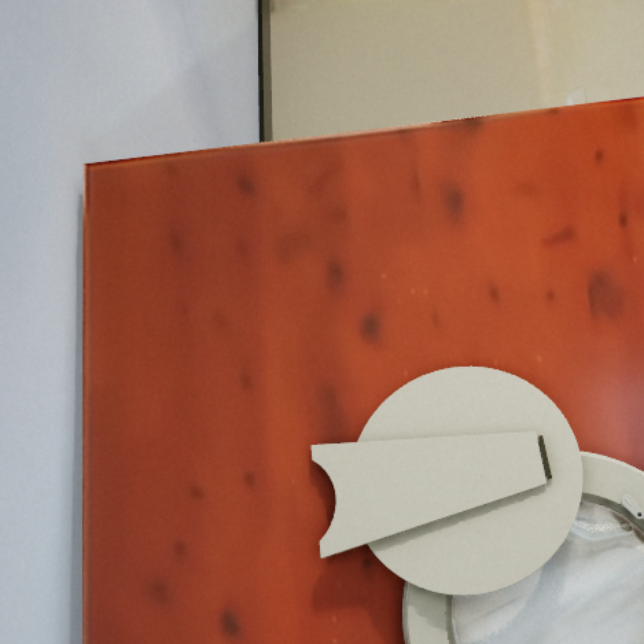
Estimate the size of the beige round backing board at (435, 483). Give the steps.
True span ≈ 18.3 cm
Endpoints: (335, 492), (582, 471)
Span in pixels = sqrt((582 - 335)^2 + (492 - 471)^2) = 248 px
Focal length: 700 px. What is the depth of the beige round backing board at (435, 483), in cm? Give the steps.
Distance = focal length * true span / span in pixels = 700 * 18.3 / 248 = 51.7 cm
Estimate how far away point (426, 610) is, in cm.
50.2
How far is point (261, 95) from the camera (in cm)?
140.2
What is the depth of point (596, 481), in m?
0.514
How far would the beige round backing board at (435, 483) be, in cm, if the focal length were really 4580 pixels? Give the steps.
Distance = focal length * true span / span in pixels = 4580 * 18.3 / 248 = 338.0 cm
